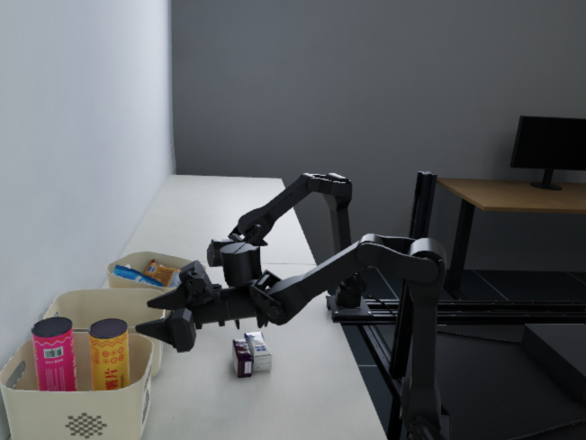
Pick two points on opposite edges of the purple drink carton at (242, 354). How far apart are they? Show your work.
Real size ≈ 9.3 cm
Opposite edges: (242, 339), (242, 377)
Apparent size = 377 - 339 = 38 px
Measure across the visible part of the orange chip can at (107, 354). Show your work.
Real size ≈ 6.6 cm
Opposite edges: (90, 355), (128, 353)
Apparent size = sqrt((128 - 90)^2 + (355 - 353)^2) = 38 px
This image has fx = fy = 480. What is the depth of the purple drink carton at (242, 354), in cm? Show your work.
Distance from the camera = focal length * real size / apparent size = 480 * 9.3 / 38 = 117.5 cm
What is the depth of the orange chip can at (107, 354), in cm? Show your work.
Distance from the camera = focal length * real size / apparent size = 480 * 6.6 / 38 = 83.4 cm
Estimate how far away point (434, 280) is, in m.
0.690
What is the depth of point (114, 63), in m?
1.661
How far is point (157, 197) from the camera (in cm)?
249.7
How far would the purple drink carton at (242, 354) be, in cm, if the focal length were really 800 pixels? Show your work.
Distance from the camera = focal length * real size / apparent size = 800 * 9.3 / 38 = 195.8 cm
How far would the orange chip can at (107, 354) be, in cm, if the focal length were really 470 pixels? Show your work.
Distance from the camera = focal length * real size / apparent size = 470 * 6.6 / 38 = 81.6 cm
